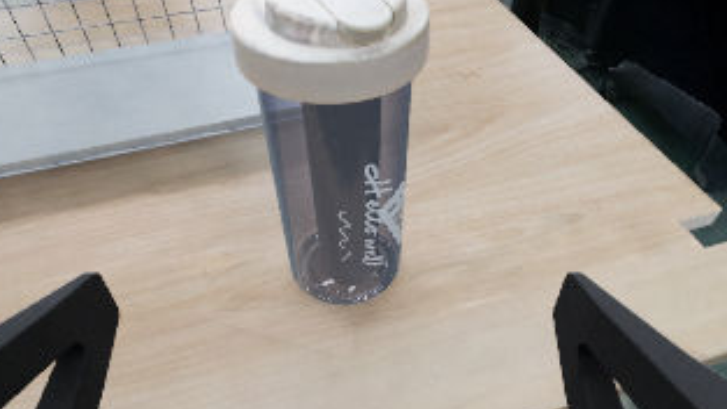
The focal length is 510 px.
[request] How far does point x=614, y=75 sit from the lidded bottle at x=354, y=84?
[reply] ~1565 mm
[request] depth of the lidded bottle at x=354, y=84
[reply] ~197 mm
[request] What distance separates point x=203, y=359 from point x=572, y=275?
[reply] ~243 mm
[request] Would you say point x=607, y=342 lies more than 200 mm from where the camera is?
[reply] No
